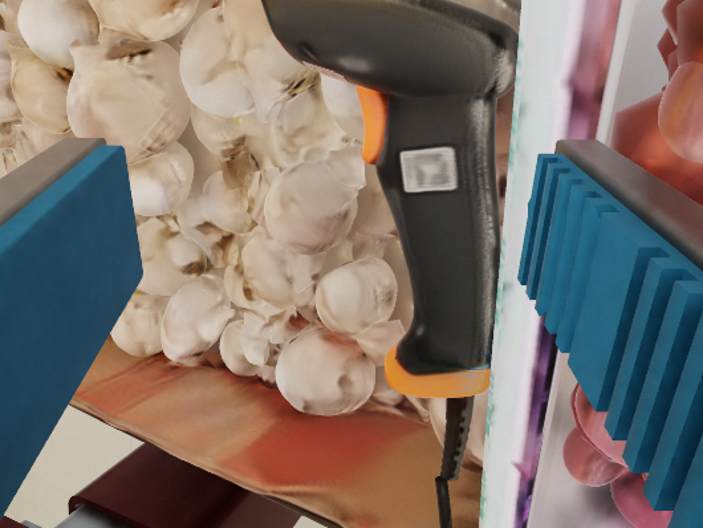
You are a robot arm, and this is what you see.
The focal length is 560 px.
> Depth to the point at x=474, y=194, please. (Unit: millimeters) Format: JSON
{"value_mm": 203}
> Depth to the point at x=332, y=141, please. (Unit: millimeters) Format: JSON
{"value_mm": 287}
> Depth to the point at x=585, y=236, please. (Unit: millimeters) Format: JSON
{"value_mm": 65}
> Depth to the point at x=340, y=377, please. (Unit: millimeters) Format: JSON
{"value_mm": 322}
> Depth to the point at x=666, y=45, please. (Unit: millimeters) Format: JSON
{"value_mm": 198}
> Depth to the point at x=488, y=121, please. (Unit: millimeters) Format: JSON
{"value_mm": 200}
